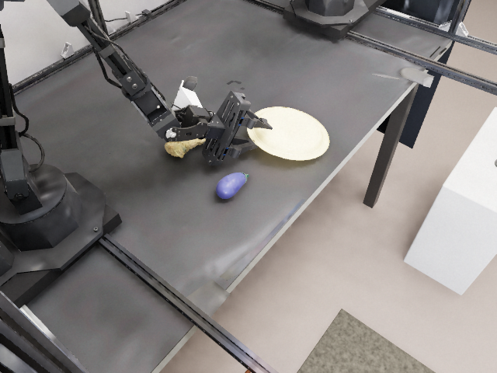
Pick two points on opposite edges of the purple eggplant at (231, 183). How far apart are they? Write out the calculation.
Real span: about 3.7 cm
Edges: (224, 176), (238, 190)
Span in the image = sqrt((238 - 224)^2 + (190 - 176)^2) = 20 px
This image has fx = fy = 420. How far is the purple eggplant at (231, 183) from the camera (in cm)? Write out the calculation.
Depth = focal length * real span / span in the image = 420 * 3.7 / 20 = 77.7 cm
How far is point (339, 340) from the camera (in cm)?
136.2
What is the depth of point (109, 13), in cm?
117.1
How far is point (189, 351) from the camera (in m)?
1.354
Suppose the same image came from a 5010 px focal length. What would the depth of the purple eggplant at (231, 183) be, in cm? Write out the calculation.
Depth = focal length * real span / span in the image = 5010 * 3.7 / 20 = 926.9 cm
